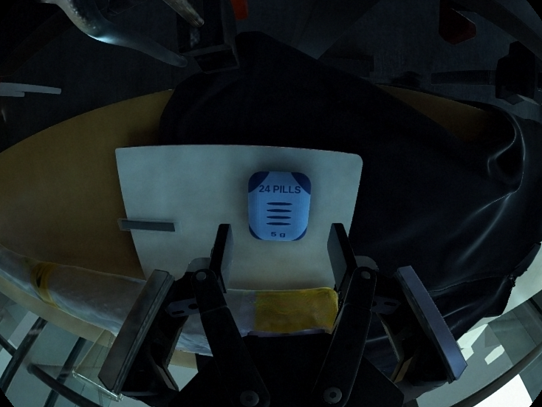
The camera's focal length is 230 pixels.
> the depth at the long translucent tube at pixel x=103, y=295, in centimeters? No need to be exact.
About 17 cm.
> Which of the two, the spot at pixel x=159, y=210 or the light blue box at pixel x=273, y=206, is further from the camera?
I'd go with the spot at pixel x=159, y=210.
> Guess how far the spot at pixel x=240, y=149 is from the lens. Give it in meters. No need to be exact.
Roughly 0.15 m from the viewpoint.
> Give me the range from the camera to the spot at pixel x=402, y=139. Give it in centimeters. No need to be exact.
Roughly 14 cm from the viewpoint.
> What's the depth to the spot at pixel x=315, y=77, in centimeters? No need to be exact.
The spot at pixel x=315, y=77 sits about 13 cm away.
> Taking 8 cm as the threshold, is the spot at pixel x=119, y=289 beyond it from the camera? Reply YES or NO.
YES.
